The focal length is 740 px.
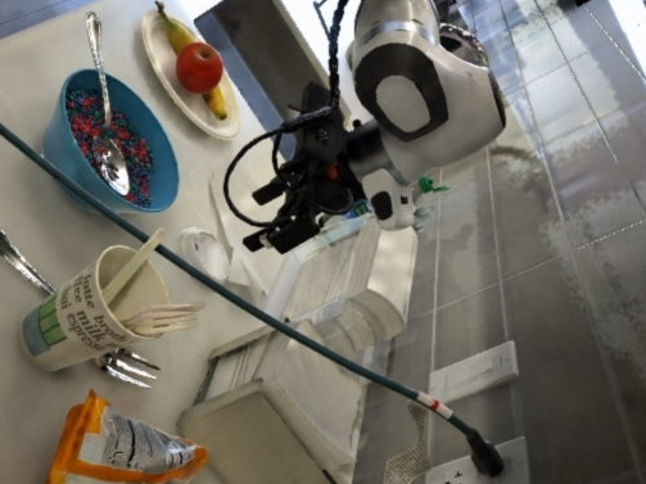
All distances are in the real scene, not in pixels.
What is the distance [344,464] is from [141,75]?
610 mm

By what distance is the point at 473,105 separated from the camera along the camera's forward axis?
0.774 meters

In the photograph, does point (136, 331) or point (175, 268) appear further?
point (175, 268)

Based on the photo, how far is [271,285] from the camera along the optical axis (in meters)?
1.107

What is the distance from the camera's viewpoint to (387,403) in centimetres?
93.3

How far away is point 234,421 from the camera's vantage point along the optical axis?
2.522 ft

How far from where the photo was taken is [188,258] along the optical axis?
0.933 m

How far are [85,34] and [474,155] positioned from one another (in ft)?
2.663

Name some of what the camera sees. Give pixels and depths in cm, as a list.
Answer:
- blue cable (254, 310): 68.8 cm
- blue bowl (161, 195): 86.1 cm
- folded paper towels (398, 266): 102.8 cm
- fork (148, 322): 63.7 cm

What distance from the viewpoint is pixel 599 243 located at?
37.95 inches

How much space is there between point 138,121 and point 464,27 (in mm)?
1948

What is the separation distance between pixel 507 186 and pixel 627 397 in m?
0.612

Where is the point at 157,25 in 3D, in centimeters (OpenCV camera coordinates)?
(-25.3, -33.2, 113.0)

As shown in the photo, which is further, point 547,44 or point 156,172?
point 547,44

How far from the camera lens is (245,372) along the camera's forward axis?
0.821 meters

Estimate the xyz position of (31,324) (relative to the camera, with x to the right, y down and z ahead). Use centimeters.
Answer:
(-25.5, 7.2, 64.6)

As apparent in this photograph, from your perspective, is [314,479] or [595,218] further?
[595,218]

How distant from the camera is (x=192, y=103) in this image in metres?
1.142
